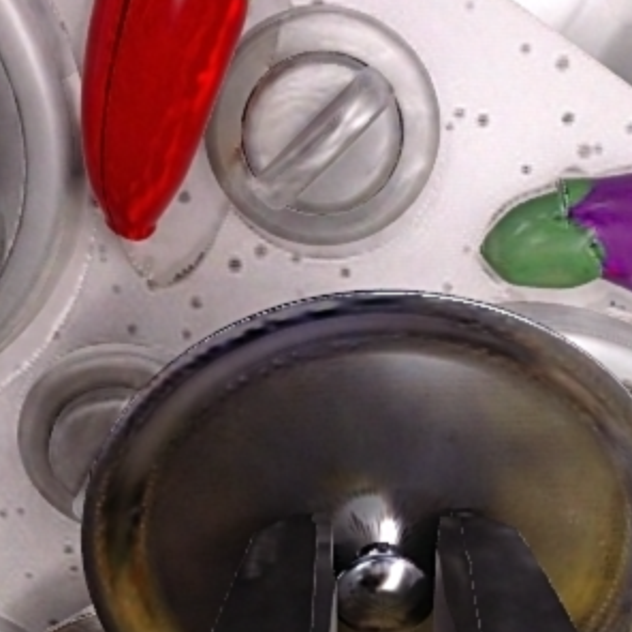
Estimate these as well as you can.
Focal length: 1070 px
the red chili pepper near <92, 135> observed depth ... 22.6 centimetres
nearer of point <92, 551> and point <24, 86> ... point <92, 551>
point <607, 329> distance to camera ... 25.7 centimetres
